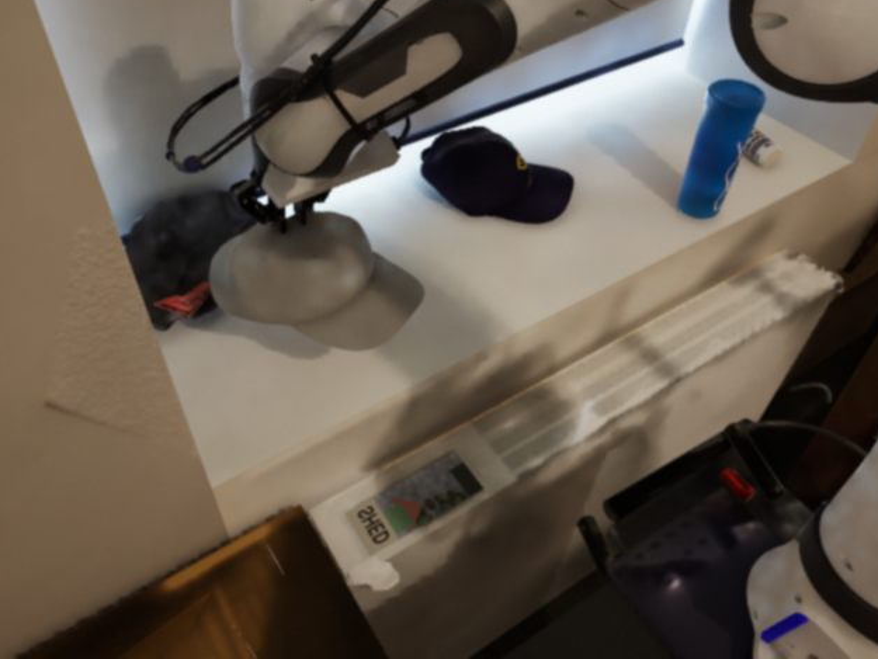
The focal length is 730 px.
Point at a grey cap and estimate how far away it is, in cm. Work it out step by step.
Position in the image: (320, 255)
Opposite edges: (223, 245), (418, 306)
Apparent span = sqrt((418 - 223)^2 + (306 - 245)^2) = 204 px
Physical span ≈ 26.0 cm
Distance = focal length * physical span / apparent span = 730 * 26.0 / 204 = 93.0 cm
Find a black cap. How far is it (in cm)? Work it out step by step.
Position in the image: (475, 165)
Opposite edges: (431, 145), (557, 216)
Apparent span = sqrt((557 - 431)^2 + (216 - 145)^2) = 145 px
Physical span ≈ 25.0 cm
Distance = focal length * physical span / apparent span = 730 * 25.0 / 145 = 125.9 cm
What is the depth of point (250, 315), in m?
0.893
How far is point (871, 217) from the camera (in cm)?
153.0
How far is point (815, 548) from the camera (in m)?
0.622
